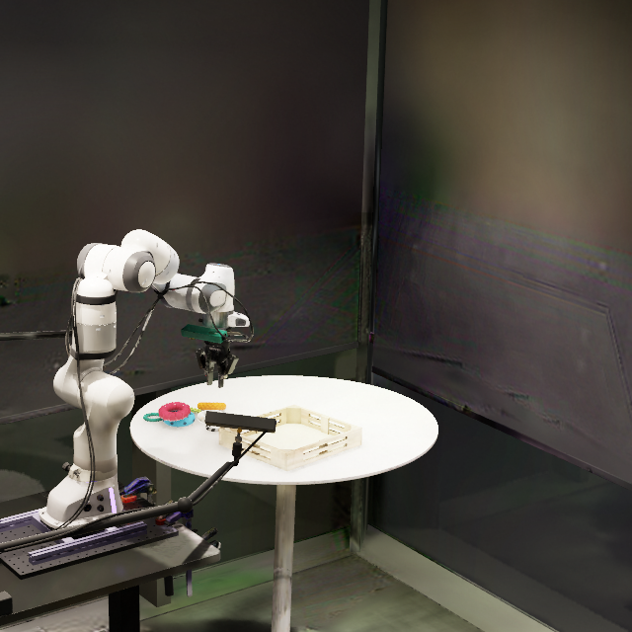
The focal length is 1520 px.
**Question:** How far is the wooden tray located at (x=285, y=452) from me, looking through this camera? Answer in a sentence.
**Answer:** It's roughly 4.19 metres from the lens.

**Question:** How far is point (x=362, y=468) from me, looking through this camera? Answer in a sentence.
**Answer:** It's roughly 4.23 metres from the lens.

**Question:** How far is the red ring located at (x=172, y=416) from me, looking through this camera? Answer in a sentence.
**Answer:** It's roughly 4.49 metres from the lens.

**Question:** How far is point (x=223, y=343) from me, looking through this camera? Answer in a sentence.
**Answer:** It's roughly 4.36 metres from the lens.

